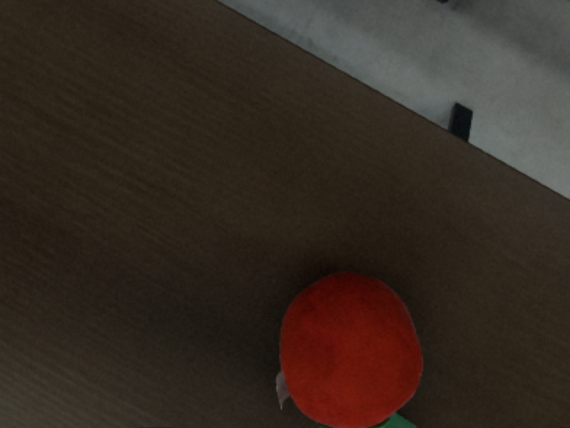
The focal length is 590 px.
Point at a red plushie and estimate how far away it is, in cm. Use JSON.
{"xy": [348, 318], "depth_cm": 19.4}
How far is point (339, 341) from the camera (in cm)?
19.0
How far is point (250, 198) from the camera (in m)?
0.23
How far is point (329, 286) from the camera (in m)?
0.21
